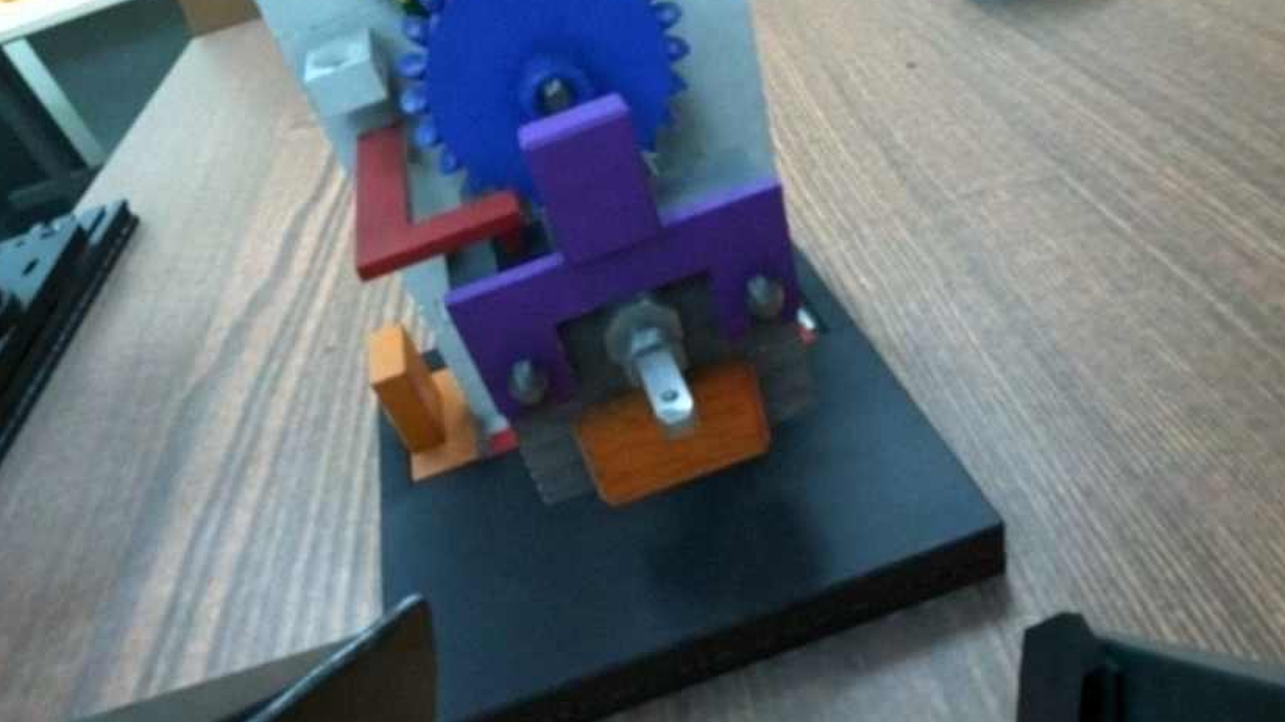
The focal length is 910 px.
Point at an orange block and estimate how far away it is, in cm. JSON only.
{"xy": [409, 381], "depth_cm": 27.9}
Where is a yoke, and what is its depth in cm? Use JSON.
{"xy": [605, 152], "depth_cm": 16.3}
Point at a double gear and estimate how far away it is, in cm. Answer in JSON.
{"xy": [521, 25], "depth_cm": 18.8}
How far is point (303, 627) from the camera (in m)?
0.283
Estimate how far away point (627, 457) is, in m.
0.213
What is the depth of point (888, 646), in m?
0.228
